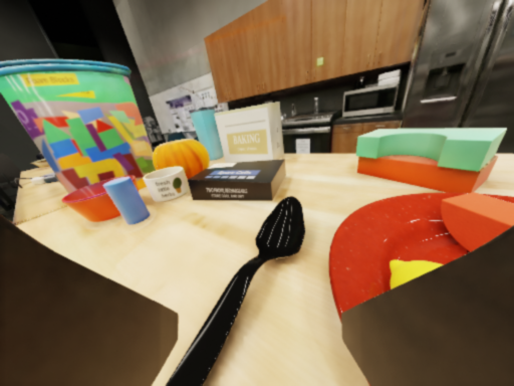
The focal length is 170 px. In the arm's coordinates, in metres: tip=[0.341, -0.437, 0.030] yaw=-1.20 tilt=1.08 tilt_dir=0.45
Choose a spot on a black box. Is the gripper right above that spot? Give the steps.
Black box: at (215, 178)
Where the gripper would land: (274, 378)
Offset right in the picture: about -0.083 m
Offset up in the picture: about 0.252 m
Picture right, in the arm's axes = (cos(yaw), sin(yaw)) = (cos(-1.20), sin(-1.20)) = (0.362, -0.932)
Picture up, in the arm's axes = (-sin(yaw), cos(yaw)) = (0.932, 0.362)
Move = offset right * picture right + offset up * picture up = -0.083 * (0.362, -0.932) + 0.252 * (0.932, 0.362) = (0.205, 0.169) m
Target = tip + move = (0.341, -0.437) + (0.205, 0.169) = (0.546, -0.268) m
Length of the move = sqrt(0.205^2 + 0.169^2) = 0.266 m
Lined up (within 0.02 m)? 0.266 >= 0.02, so no
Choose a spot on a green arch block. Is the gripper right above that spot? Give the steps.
Green arch block: at (476, 150)
Where the gripper would land: (274, 378)
Offset right in the picture: about 0.259 m
Offset up in the picture: about 0.157 m
Picture right, in the arm's axes = (cos(yaw), sin(yaw)) = (cos(-1.20), sin(-1.20)) = (0.362, -0.932)
Picture up, in the arm's axes = (-sin(yaw), cos(yaw)) = (0.932, 0.362)
Move = offset right * picture right + offset up * picture up = 0.259 * (0.362, -0.932) + 0.157 * (0.932, 0.362) = (0.240, -0.185) m
Target = tip + move = (0.341, -0.437) + (0.240, -0.185) = (0.581, -0.622) m
Length of the move = sqrt(0.240^2 + (-0.185)^2) = 0.303 m
Lined up (within 0.02 m)? 0.303 >= 0.02, so no
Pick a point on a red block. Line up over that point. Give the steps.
Red block: at (457, 179)
Where the gripper would land: (274, 378)
Offset right in the picture: about 0.260 m
Offset up in the picture: about 0.164 m
Picture right, in the arm's axes = (cos(yaw), sin(yaw)) = (cos(-1.20), sin(-1.20)) = (0.362, -0.932)
Picture up, in the arm's axes = (-sin(yaw), cos(yaw)) = (0.932, 0.362)
Move = offset right * picture right + offset up * picture up = 0.260 * (0.362, -0.932) + 0.164 * (0.932, 0.362) = (0.247, -0.183) m
Target = tip + move = (0.341, -0.437) + (0.247, -0.183) = (0.588, -0.620) m
Length of the move = sqrt(0.247^2 + (-0.183)^2) = 0.307 m
Lined up already (within 0.02 m)? 0.307 >= 0.02, so no
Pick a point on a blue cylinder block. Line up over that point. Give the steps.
Blue cylinder block: at (134, 213)
Where the gripper would land: (274, 378)
Offset right in the picture: about -0.220 m
Offset up in the picture: about 0.200 m
Picture right, in the arm's axes = (cos(yaw), sin(yaw)) = (cos(-1.20), sin(-1.20)) = (0.362, -0.932)
Picture up, in the arm's axes = (-sin(yaw), cos(yaw)) = (0.932, 0.362)
Move = offset right * picture right + offset up * picture up = -0.220 * (0.362, -0.932) + 0.200 * (0.932, 0.362) = (0.107, 0.277) m
Target = tip + move = (0.341, -0.437) + (0.107, 0.277) = (0.448, -0.160) m
Length of the move = sqrt(0.107^2 + 0.277^2) = 0.297 m
Lined up already (within 0.02 m)? 0.297 >= 0.02, so no
